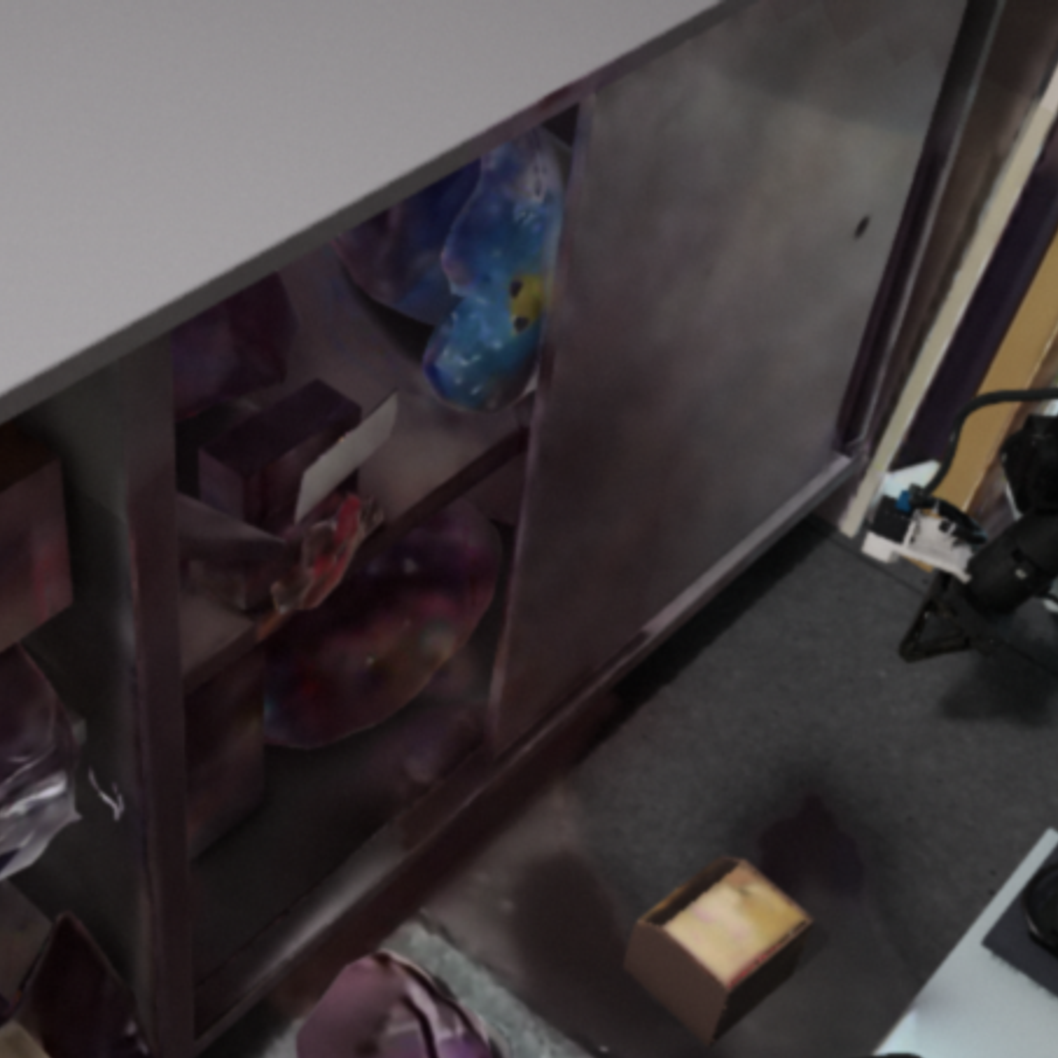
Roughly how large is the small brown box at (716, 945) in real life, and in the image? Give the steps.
Actual size: about 13.7 cm
Edge pixels: (661, 1001), (775, 887)
Size in pixels = sqrt((775 - 661)^2 + (1001 - 887)^2) = 161 px
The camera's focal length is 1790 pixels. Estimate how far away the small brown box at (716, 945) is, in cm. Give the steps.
Depth = focal length * actual size / size in pixels = 1790 * 13.7 / 161 = 152.3 cm
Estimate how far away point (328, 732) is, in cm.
148.1
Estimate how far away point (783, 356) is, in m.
1.590
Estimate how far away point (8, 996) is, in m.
1.188
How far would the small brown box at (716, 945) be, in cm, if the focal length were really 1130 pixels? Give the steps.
Depth = focal length * actual size / size in pixels = 1130 * 13.7 / 161 = 96.2 cm
